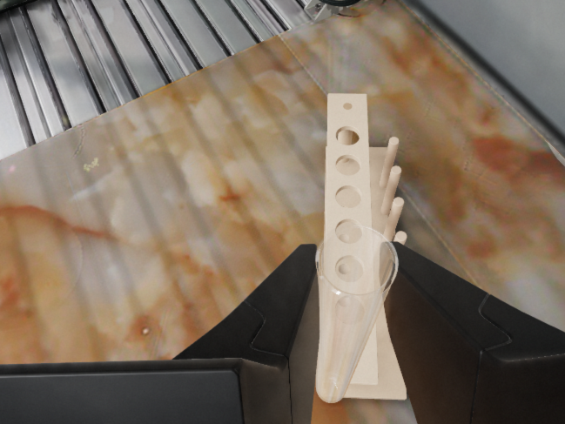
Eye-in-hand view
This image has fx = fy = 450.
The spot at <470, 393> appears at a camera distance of 6 cm.
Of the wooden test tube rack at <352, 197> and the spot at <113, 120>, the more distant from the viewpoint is the spot at <113, 120>.
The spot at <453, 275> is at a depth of 8 cm.
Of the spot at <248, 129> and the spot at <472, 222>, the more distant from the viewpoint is the spot at <248, 129>.
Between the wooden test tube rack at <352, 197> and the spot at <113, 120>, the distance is 28 cm.
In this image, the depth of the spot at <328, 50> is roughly 53 cm.
